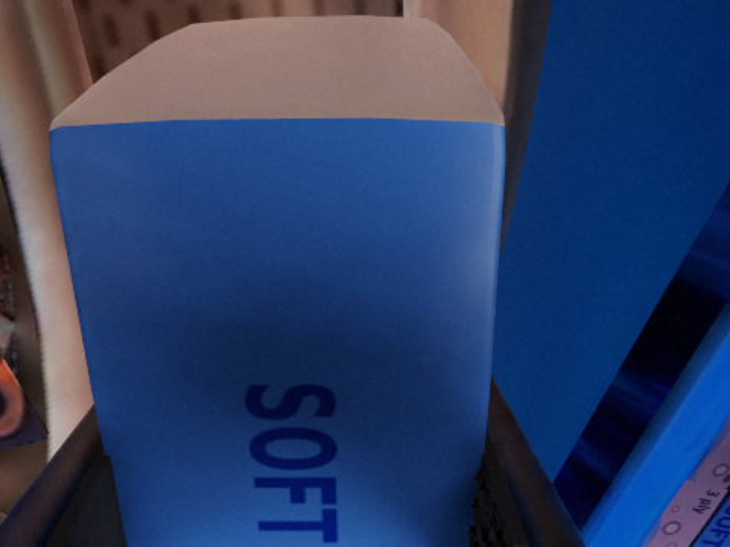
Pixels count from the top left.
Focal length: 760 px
The depth of point (653, 461) exceeds that of point (332, 278) by 16.9 cm.
In camera coordinates, point (412, 204) has a depth of 9.2 cm.
The photo places point (40, 385) at a depth of 122.2 cm.
Point (420, 199) sits 9.2 cm from the camera.
Seen from the camera, point (437, 201) lies at a depth of 9.2 cm.
Point (394, 99) appears at a camera distance of 9.3 cm.
A straight line from point (437, 201) to point (332, 278) would be 1.6 cm long.
